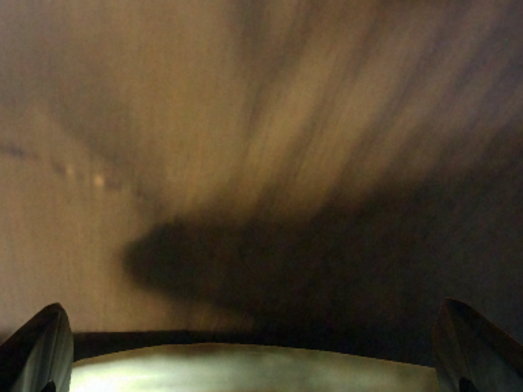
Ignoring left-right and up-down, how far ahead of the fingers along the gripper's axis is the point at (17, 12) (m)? 0.008
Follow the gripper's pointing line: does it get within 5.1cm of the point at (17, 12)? no
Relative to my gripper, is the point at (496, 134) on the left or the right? right
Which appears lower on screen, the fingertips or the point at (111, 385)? the point at (111, 385)
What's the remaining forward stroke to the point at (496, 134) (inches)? 0.4
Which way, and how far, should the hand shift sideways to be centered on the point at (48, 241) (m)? left 0.045
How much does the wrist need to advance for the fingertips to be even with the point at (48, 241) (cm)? 1.5
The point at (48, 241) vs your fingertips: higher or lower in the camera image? higher
